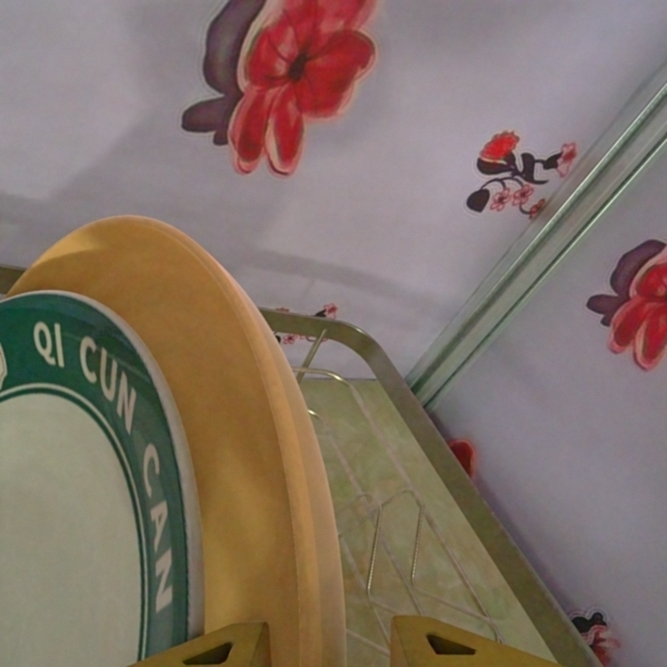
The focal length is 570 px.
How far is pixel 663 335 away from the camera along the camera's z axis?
16.83 inches

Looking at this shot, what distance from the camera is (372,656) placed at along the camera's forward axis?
0.311 meters

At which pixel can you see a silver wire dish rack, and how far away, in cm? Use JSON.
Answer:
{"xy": [493, 531], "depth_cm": 26.3}

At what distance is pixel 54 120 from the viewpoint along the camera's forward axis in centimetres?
24.6

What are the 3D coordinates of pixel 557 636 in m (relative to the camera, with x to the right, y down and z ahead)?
(0.092, 0.124, 0.235)

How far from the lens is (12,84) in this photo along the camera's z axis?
23.0 cm

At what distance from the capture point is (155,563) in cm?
10.9

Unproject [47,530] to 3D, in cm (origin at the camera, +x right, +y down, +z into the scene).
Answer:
(-7.1, 4.9, 14.2)

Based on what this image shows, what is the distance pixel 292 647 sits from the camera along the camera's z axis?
10.7 cm

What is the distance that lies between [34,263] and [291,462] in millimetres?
132

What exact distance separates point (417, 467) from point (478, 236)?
0.191m

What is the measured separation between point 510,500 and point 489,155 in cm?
29.5

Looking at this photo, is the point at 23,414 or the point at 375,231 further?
the point at 375,231

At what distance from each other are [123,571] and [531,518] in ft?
1.448

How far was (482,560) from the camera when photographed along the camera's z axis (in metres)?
0.420

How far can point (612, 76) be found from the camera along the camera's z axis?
0.397 m

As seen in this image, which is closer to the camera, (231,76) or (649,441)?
(231,76)

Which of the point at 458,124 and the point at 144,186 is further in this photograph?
the point at 458,124
